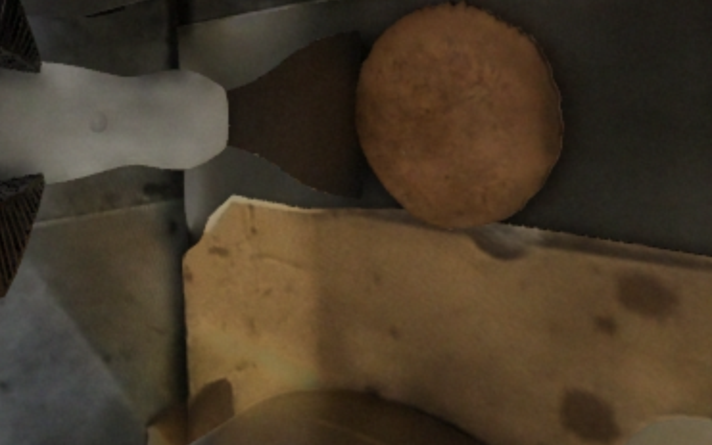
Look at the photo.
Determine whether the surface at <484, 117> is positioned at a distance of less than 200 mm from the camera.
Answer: Nope.
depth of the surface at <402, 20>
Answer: 32.3 cm.
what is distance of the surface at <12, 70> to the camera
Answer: 15.9 cm.
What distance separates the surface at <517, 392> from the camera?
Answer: 33.4 cm.
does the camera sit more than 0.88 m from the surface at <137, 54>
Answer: Nope.
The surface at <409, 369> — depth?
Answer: 36.8 cm.
